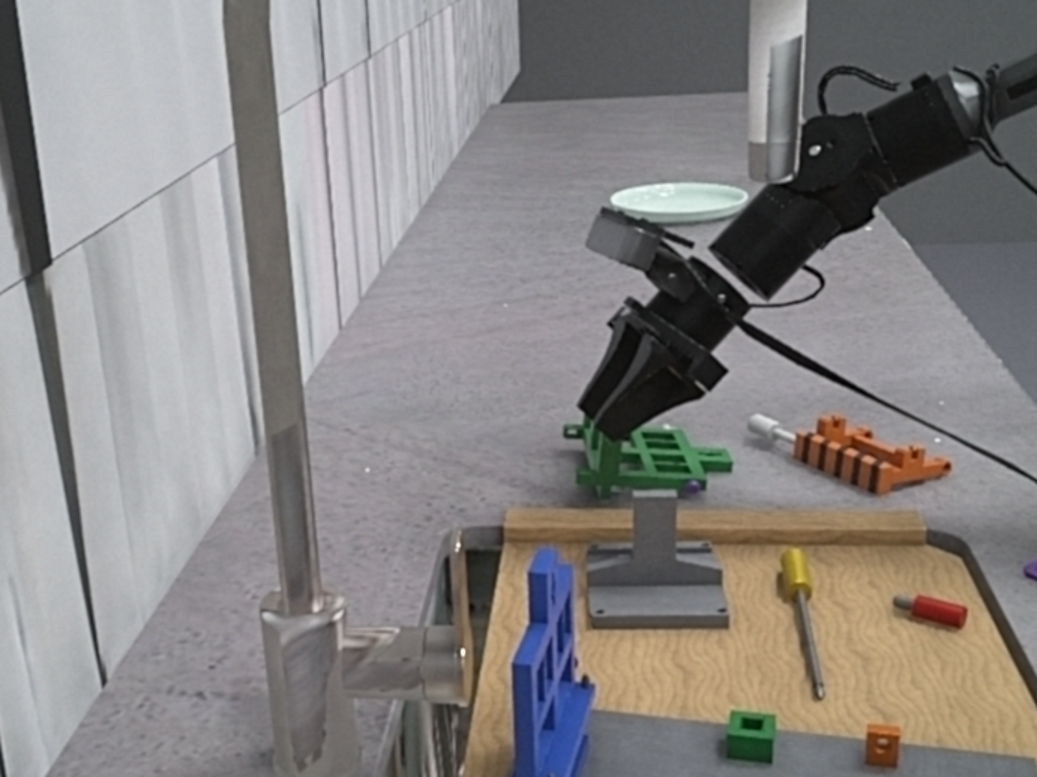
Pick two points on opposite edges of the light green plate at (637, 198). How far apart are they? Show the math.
Physical size ≈ 19.1 cm
Opposite edges: (610, 202), (744, 202)
Size in the image = 744 - 610 = 134 px
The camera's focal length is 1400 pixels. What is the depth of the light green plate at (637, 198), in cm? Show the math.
Distance = focal length · physical size / size in the image = 1400 · 19.1 / 134 = 199.6 cm
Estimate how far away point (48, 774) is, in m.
0.774
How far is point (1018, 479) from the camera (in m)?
1.058
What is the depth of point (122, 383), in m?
0.894
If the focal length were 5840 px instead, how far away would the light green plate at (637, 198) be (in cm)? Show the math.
Distance = focal length · physical size / size in the image = 5840 · 19.1 / 134 = 832.4 cm
